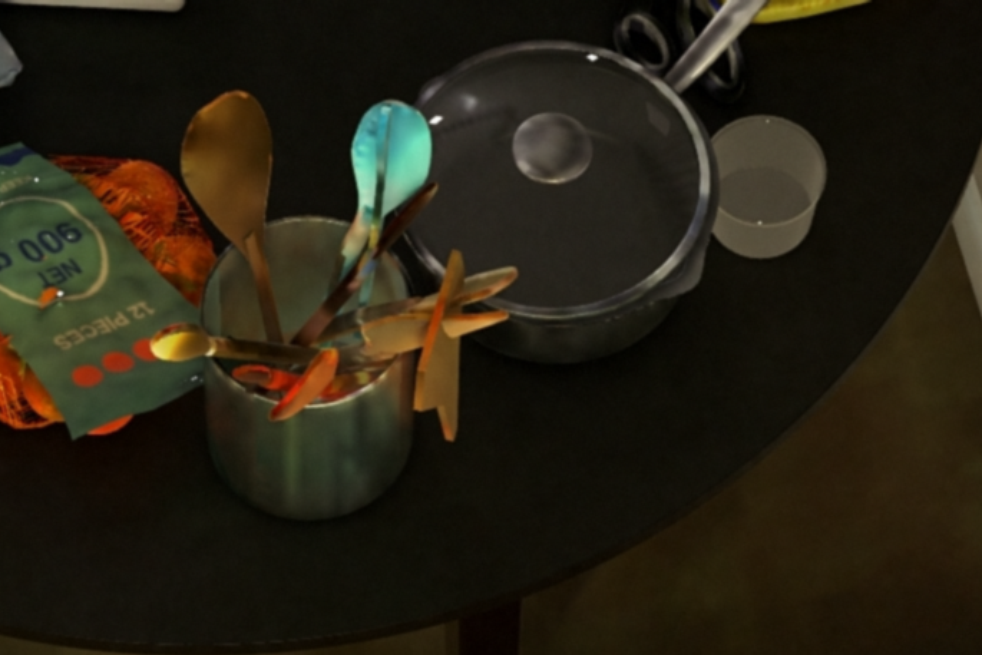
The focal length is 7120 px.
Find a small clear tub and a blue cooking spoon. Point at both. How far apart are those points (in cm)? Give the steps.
Small clear tub: at (777, 201), depth ≈ 453.7 cm
Blue cooking spoon: at (410, 158), depth ≈ 435.1 cm
Gap in the image plane ≈ 23.3 cm
Depth gap = 453.7 - 435.1 = 18.6 cm
Distance = sqrt(gap in the image plane^2 + depth gap^2) = sqrt(23.3^2 + 18.6^2) = 29.8 cm
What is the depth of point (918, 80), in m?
4.646
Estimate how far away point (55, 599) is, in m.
4.470
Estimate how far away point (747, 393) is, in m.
4.542
